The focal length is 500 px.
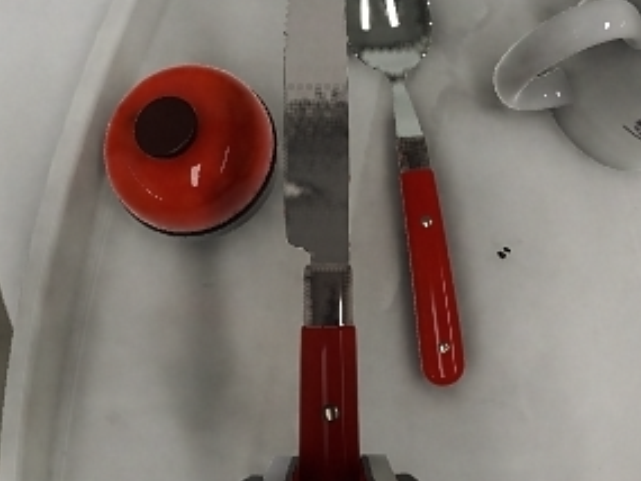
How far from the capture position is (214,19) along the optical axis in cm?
21.6

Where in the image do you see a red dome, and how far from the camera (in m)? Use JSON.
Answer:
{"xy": [223, 167], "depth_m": 0.170}

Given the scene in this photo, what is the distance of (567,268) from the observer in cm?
20.1

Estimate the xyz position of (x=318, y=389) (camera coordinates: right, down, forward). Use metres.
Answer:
(-0.001, 0.036, 0.115)

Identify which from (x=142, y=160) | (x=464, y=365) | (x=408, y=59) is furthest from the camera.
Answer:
(x=408, y=59)

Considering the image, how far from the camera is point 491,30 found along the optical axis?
0.703 feet

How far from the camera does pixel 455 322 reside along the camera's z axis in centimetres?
18.8

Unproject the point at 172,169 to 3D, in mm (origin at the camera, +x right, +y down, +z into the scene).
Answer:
(-51, -25, 167)

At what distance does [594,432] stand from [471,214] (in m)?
0.115

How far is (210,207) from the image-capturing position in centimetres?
17.4

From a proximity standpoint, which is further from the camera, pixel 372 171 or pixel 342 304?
pixel 372 171

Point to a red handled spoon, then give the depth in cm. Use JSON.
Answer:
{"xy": [387, 19], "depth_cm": 21.0}

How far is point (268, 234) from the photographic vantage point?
0.204 metres

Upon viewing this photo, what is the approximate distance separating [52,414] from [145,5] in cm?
18.5

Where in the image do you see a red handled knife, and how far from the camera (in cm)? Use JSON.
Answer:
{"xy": [309, 165], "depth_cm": 12.7}

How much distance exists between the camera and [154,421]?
195mm

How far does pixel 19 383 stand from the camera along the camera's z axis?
173 millimetres

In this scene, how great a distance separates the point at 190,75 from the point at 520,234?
0.147m

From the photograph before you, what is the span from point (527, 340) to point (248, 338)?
11.7 centimetres

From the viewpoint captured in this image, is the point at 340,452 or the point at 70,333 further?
the point at 70,333
